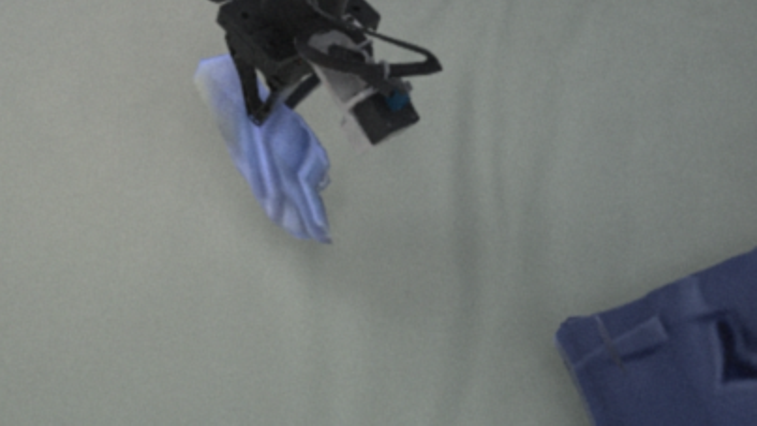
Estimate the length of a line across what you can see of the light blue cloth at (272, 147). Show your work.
Physical size ≈ 15.6 cm
Edges: (212, 56), (331, 235)
Size in the image = √((331 − 212)² + (235 − 56)²) = 215 px
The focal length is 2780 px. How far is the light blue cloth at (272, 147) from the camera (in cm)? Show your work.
Depth = focal length × physical size ÷ size in the image = 2780 × 15.6 ÷ 215 = 201.7 cm
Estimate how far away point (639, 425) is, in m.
1.893
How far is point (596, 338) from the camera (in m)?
1.933
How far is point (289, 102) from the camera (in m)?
1.988
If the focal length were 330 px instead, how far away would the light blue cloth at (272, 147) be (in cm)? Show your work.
Depth = focal length × physical size ÷ size in the image = 330 × 15.6 ÷ 215 = 23.9 cm
